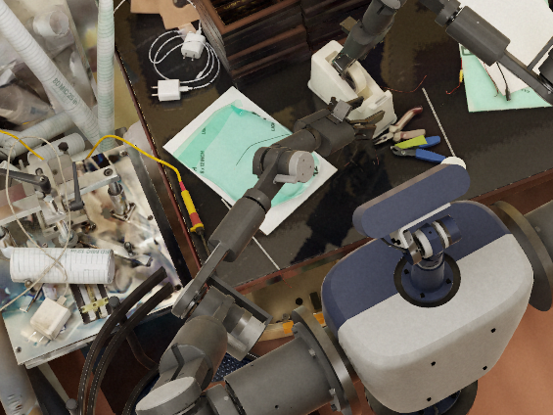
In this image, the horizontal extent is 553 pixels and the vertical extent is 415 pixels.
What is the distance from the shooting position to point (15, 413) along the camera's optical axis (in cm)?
285.6

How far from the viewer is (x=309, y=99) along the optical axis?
8.780ft

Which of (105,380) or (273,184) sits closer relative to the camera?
(273,184)

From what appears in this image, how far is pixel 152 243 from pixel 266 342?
41.2 centimetres

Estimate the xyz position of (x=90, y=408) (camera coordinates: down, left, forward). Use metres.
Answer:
(0.369, 0.341, 2.326)

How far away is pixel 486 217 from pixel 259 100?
1001mm

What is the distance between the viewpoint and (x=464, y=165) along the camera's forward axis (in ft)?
8.380

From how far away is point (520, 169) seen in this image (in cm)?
255.4

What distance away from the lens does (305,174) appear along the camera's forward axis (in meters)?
2.241

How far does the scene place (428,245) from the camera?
5.310 ft

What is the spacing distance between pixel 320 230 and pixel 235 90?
1.261 ft

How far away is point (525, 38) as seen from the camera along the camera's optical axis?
106.33 inches

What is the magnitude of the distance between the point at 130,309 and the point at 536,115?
0.920 metres

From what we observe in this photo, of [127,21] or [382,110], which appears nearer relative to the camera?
[382,110]

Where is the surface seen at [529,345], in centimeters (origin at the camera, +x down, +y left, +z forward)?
(37.3, -68.0, 340.1)

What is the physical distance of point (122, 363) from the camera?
8.824ft
